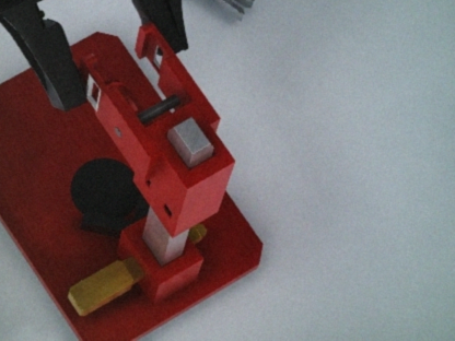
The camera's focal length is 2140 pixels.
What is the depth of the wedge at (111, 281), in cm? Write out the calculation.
Physical size ≈ 4.4 cm
Edge pixels: (72, 304), (139, 265)
Apparent size = √((139 - 72)² + (304 - 265)²) = 78 px
Depth = focal length × physical size / apparent size = 2140 × 4.4 / 78 = 120.7 cm
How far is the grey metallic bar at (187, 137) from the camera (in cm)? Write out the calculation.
Physical size ≈ 2.2 cm
Edge pixels: (178, 124), (203, 160)
Apparent size = √((203 - 178)² + (160 - 124)²) = 44 px
Depth = focal length × physical size / apparent size = 2140 × 2.2 / 44 = 107.0 cm
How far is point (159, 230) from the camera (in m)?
1.152
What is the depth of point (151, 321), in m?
1.204
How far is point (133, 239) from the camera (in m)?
1.186
